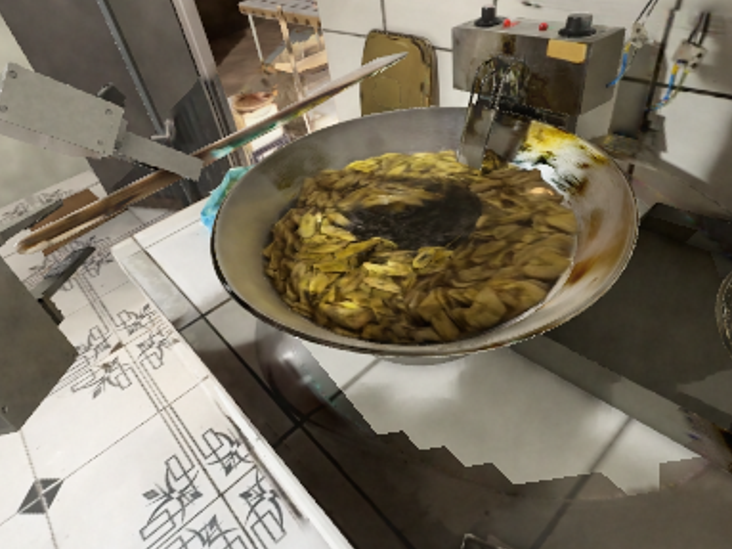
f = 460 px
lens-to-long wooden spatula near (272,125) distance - 0.573m.
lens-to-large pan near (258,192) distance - 0.784m.
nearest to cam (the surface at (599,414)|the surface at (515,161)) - The surface at (599,414).
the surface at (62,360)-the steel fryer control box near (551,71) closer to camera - The surface at (62,360).
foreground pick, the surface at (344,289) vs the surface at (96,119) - The surface at (96,119).
